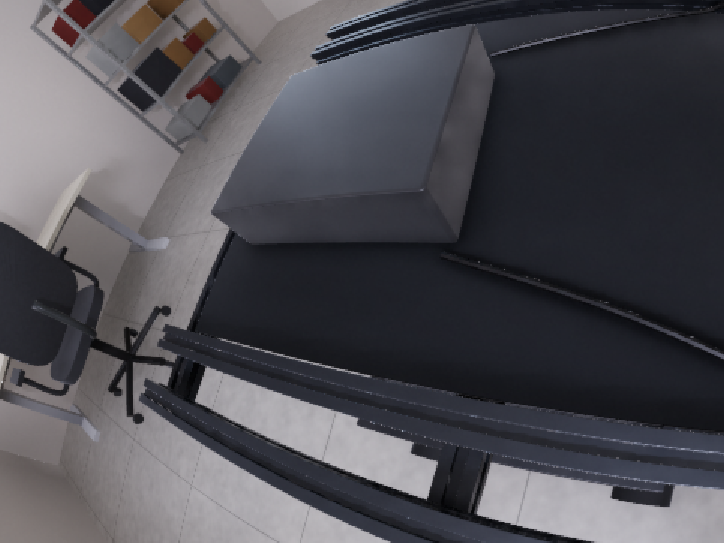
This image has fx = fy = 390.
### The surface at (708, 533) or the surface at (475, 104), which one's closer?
the surface at (475, 104)

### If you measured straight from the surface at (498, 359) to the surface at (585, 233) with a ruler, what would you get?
about 11.4 cm

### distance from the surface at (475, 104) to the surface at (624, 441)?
about 30.5 cm

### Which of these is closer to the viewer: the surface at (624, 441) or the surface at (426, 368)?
the surface at (624, 441)

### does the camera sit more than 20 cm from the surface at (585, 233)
yes

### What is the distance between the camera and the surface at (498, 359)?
about 24.8 cm

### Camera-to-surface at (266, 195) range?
about 36.0 cm

